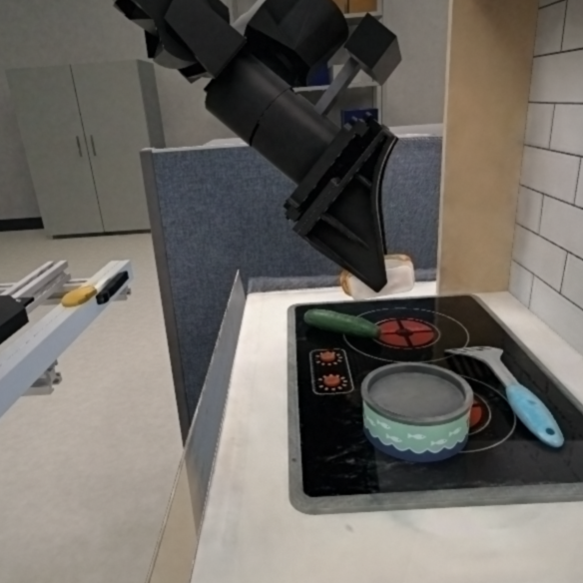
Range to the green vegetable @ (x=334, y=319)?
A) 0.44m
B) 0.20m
A) 0.44m

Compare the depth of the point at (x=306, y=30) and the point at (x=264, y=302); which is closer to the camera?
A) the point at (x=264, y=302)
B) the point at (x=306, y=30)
B) the point at (x=306, y=30)

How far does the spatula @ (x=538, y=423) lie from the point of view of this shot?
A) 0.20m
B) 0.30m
B) 0.30m

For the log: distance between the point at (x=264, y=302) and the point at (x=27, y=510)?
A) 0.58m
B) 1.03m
B) 1.03m

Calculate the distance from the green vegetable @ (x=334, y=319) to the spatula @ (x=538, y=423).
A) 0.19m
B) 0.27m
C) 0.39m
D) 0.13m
A) 0.19m

